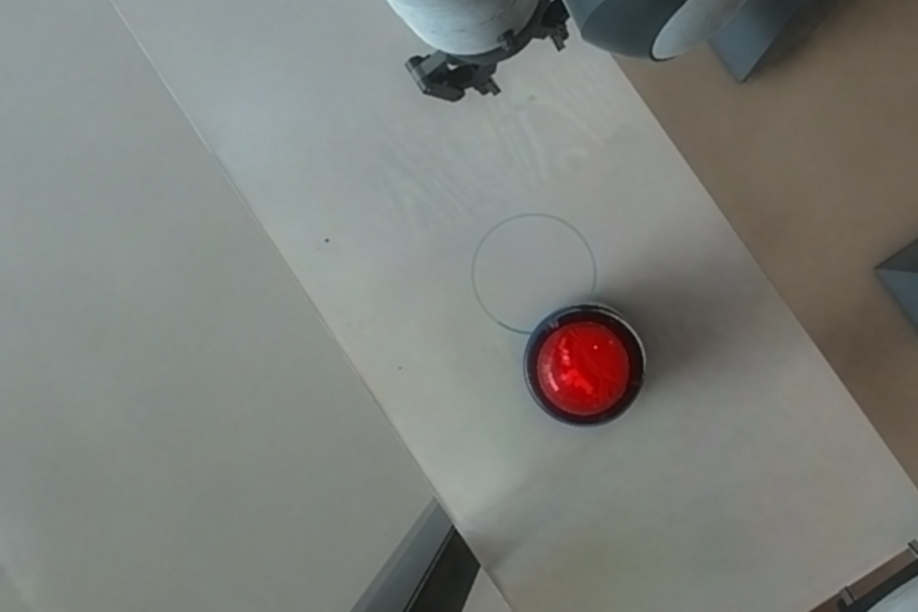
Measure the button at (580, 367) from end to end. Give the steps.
True size ~ 11.1 cm
Endpoints: (540, 408), (628, 321)
Size in pixels = sqrt((628 - 540)**2 + (408 - 321)**2) = 124 px
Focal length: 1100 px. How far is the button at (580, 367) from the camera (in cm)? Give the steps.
Distance from the camera = focal length * true size / size in pixels = 1100 * 11.1 / 124 = 98.5 cm
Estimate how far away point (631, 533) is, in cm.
105.0
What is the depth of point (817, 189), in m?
1.768
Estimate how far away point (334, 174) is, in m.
1.100
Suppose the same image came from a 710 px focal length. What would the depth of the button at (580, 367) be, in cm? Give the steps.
Distance from the camera = focal length * true size / size in pixels = 710 * 11.1 / 124 = 63.6 cm
